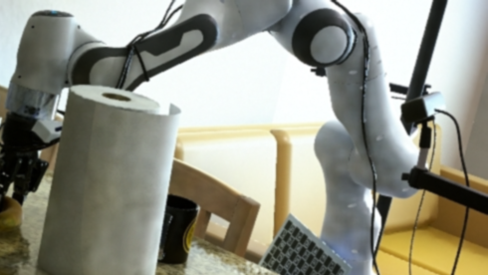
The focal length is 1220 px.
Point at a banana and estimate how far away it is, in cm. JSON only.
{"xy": [10, 222], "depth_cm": 198.3}
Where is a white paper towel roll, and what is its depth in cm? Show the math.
Pixel: (122, 172)
Opposite edges: (52, 178), (167, 197)
Span in pixels = sqrt((167 - 52)**2 + (197 - 178)**2) = 117 px
Real span ~ 17.6 cm
Distance = focal length * real span / span in pixels = 1220 * 17.6 / 117 = 183.5 cm
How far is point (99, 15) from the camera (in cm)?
329.8
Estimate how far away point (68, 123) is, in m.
1.817
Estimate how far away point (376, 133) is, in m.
2.241
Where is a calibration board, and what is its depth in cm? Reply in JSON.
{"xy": [291, 257], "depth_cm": 243.3}
